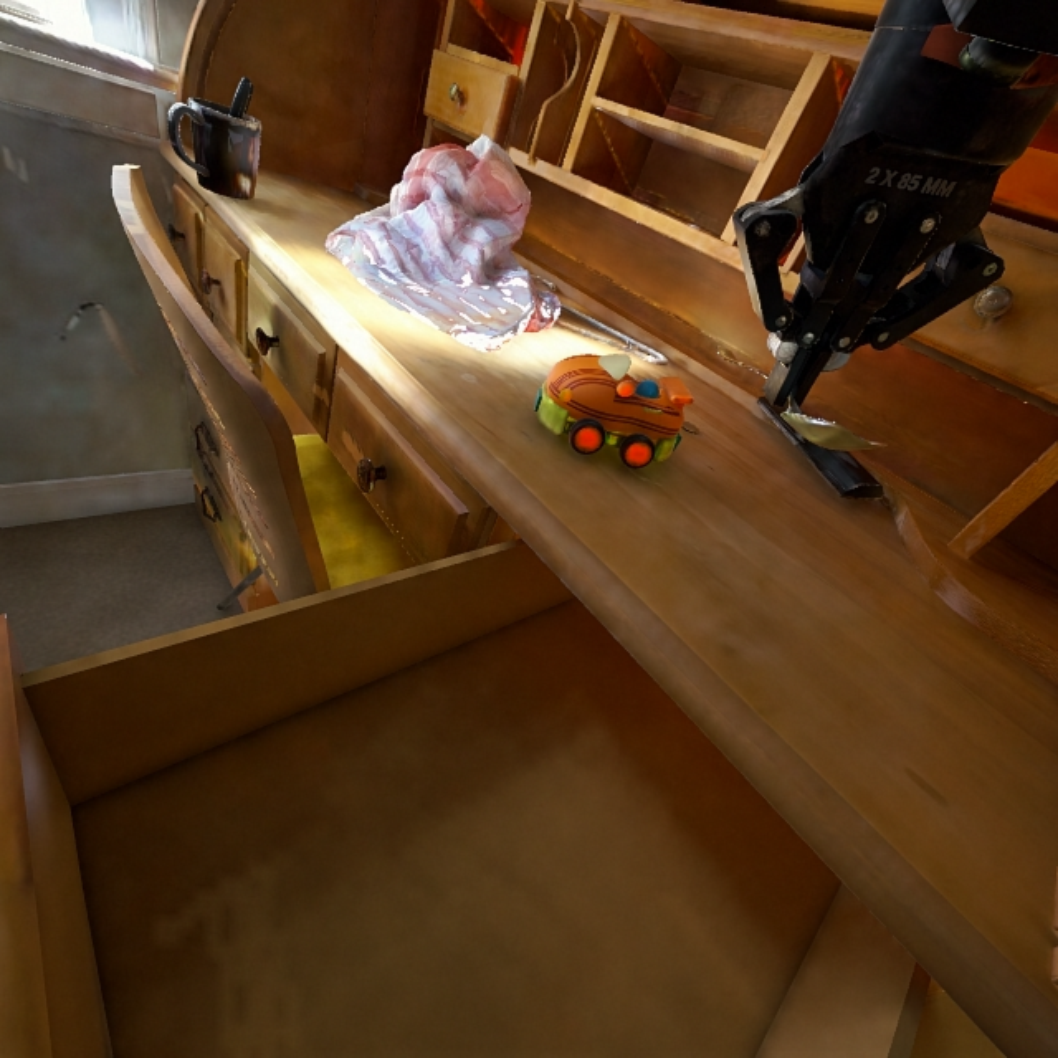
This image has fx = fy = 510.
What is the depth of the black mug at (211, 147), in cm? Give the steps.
True size ≈ 10.4 cm
Edges: (206, 189), (217, 104)
Size in the image = √((217 - 206)² + (189 - 104)²) = 86 px
Depth = focal length × true size / size in the image = 510 × 10.4 / 86 = 61.7 cm
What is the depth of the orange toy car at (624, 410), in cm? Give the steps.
True size ≈ 11.5 cm
Edges: (543, 384), (679, 429)
Size in the image = √((679 - 543)² + (429 - 384)²) = 143 px
Depth = focal length × true size / size in the image = 510 × 11.5 / 143 = 41.0 cm
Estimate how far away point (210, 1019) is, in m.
0.224
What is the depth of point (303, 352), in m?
0.540
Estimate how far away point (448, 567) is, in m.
0.340
